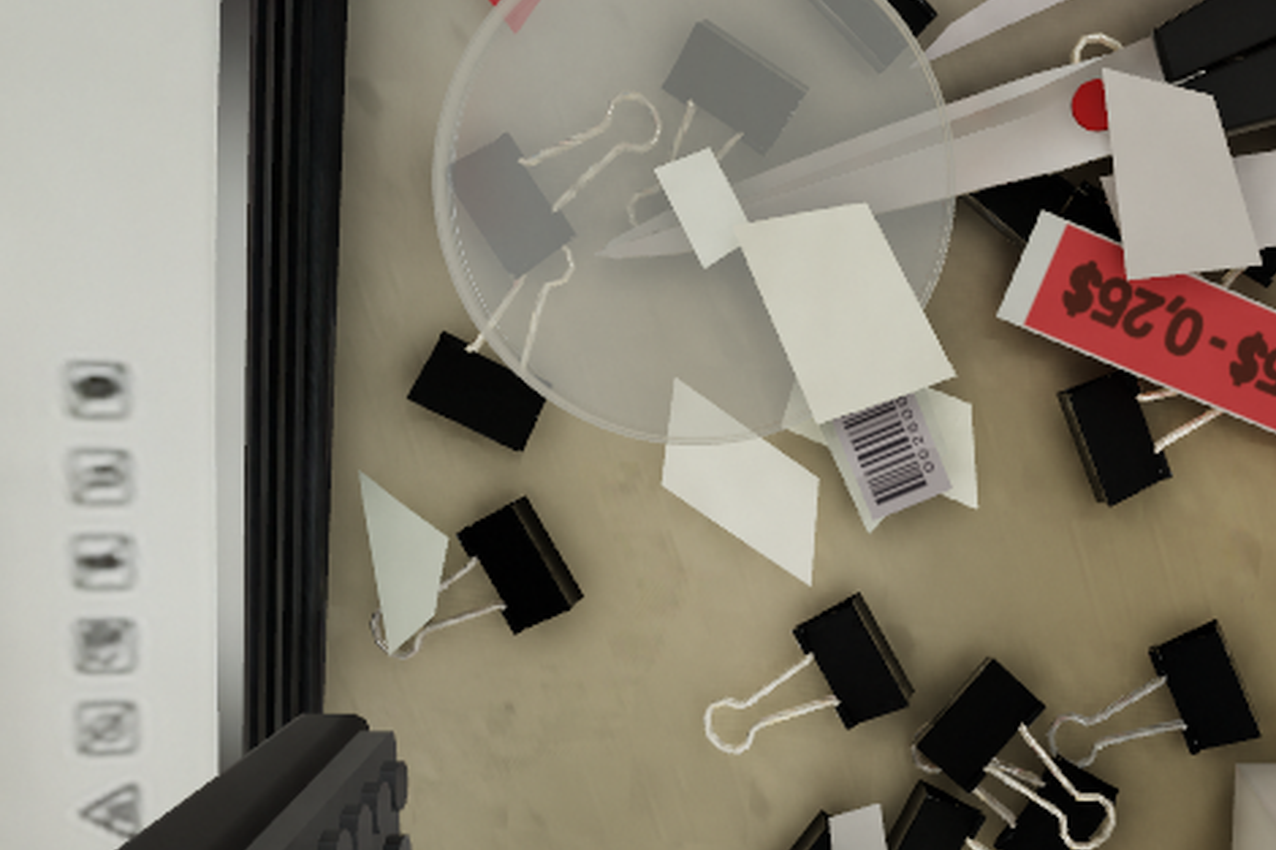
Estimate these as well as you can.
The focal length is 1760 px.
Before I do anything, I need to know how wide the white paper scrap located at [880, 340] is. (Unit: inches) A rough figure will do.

1

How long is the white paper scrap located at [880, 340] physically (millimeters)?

40

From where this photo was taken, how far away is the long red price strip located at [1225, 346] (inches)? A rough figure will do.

14

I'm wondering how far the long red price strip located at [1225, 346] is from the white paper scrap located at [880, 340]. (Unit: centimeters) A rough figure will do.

7

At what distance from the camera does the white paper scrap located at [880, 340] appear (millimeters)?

342

